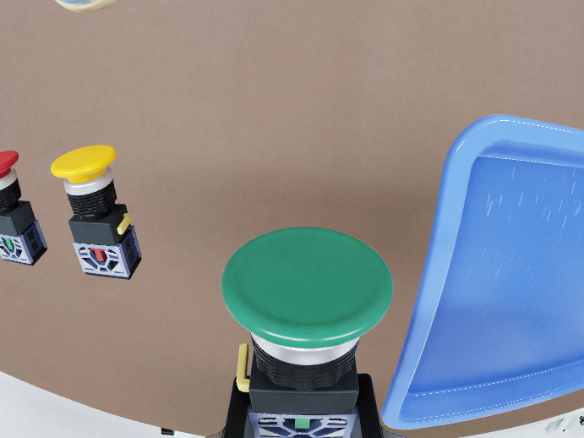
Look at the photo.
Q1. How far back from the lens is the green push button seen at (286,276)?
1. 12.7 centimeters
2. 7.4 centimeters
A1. 2

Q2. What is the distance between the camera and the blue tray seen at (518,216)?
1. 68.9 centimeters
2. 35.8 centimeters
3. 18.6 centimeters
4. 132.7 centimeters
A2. 3

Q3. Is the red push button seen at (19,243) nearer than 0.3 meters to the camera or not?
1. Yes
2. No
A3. 1

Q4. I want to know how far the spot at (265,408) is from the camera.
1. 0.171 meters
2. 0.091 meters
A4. 2

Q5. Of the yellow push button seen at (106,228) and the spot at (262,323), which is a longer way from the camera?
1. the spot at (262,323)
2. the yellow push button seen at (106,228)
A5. 2

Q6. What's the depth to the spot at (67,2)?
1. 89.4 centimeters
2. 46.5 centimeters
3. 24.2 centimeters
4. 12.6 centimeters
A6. 4

